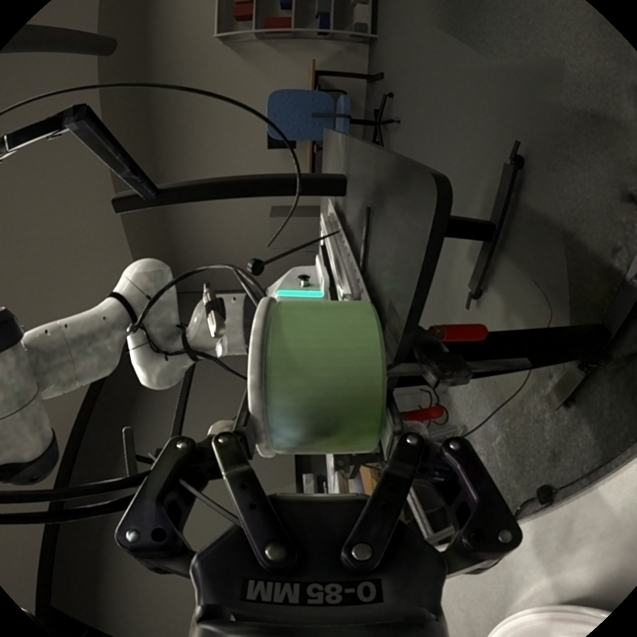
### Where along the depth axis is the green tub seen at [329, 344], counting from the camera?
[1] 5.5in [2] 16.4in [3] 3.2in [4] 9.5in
1

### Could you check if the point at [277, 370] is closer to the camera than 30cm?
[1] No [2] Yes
2

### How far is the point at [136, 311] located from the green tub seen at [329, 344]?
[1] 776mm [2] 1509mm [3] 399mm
3

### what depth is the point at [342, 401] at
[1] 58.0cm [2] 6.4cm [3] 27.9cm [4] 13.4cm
4

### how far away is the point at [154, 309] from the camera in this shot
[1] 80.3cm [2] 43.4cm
2

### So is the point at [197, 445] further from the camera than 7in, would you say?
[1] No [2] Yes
1

